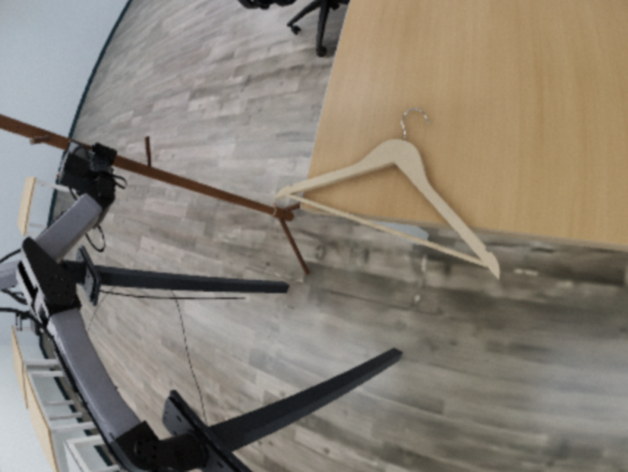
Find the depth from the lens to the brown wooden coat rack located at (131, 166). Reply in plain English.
82.6 centimeters, roughly.
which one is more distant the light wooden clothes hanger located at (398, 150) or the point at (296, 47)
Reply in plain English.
The point at (296, 47) is deeper.
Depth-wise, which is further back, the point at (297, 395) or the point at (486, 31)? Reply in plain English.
I'd go with the point at (297, 395).
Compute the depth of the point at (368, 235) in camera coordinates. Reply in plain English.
That's 138.4 centimeters.
